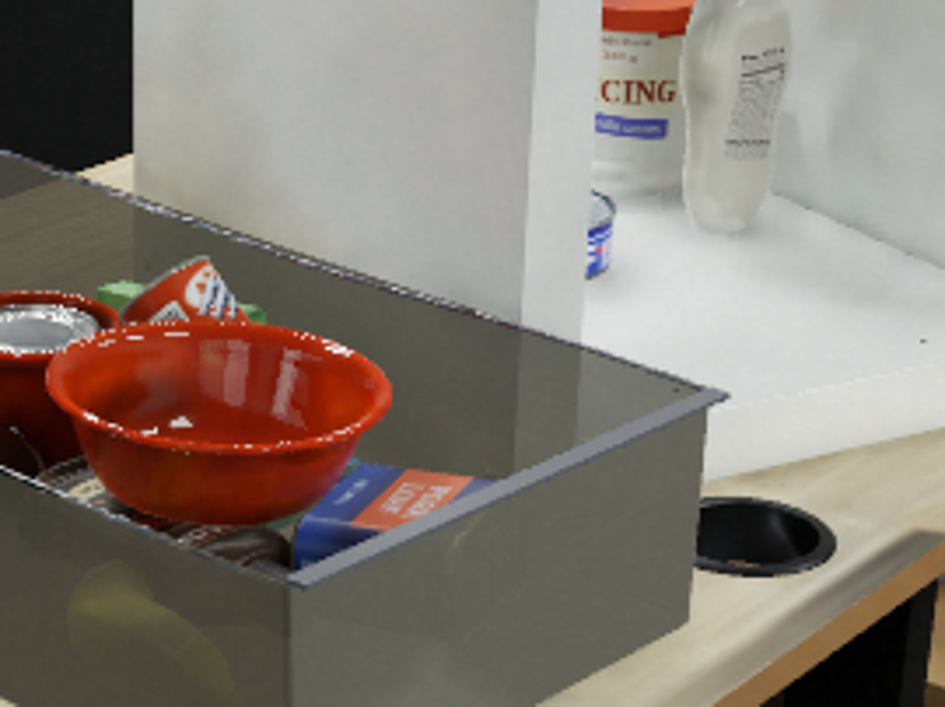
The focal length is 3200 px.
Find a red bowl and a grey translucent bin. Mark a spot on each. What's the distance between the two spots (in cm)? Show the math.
Red bowl: pixel (138, 407), depth ≈ 152.1 cm
Grey translucent bin: pixel (246, 684), depth ≈ 126.6 cm
Difference in the image plane ≈ 13.2 cm
Depth difference = 152.1 - 126.6 = 25.5 cm
Straight-line distance = √(difference in the image plane² + depth difference²) = √(13.2² + 25.5²) = 28.7 cm
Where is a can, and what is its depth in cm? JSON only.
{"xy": [29, 334], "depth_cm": 157.2}
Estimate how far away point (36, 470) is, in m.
1.530
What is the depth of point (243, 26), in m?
1.694
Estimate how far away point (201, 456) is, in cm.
140.5
